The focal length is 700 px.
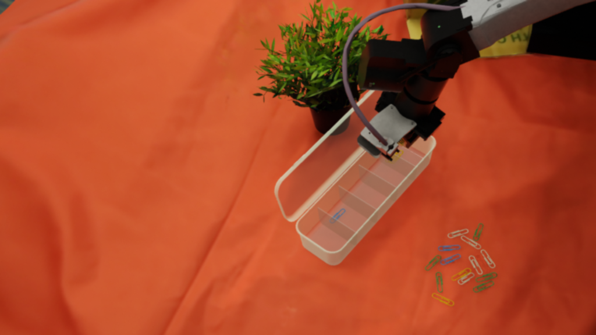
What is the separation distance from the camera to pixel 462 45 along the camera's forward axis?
91.7 cm

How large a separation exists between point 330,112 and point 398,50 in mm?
252

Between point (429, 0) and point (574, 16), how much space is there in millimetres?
273

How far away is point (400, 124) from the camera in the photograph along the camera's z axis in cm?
105.0

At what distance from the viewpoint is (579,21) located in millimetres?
1305

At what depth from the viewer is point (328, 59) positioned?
1.14 m

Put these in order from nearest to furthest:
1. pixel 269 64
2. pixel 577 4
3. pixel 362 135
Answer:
1. pixel 577 4
2. pixel 362 135
3. pixel 269 64

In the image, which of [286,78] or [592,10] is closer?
[286,78]

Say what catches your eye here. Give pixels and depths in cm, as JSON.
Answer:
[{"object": "green plant", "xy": [325, 89], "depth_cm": 112.9}]

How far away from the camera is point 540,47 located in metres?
1.32

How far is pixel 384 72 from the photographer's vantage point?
3.180ft

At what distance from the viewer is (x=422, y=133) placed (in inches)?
41.62

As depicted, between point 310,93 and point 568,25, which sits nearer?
point 310,93

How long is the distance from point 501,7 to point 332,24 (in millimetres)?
344

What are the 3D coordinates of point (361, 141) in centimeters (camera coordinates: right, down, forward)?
(9.6, -4.0, 105.6)

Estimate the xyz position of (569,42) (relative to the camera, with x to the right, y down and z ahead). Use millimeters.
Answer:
(505, -232, 1296)

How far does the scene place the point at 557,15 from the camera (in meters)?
1.32
